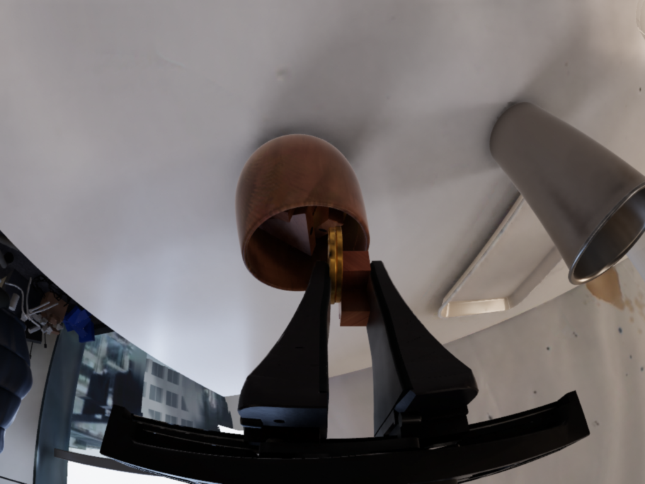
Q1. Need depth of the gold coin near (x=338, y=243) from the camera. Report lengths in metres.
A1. 0.124 meters or so.

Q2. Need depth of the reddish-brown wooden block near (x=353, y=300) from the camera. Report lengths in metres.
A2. 0.128 meters or so.

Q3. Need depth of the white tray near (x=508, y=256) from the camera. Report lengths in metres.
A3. 0.335 meters or so.

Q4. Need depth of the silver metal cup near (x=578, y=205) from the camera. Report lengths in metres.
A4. 0.128 meters or so.

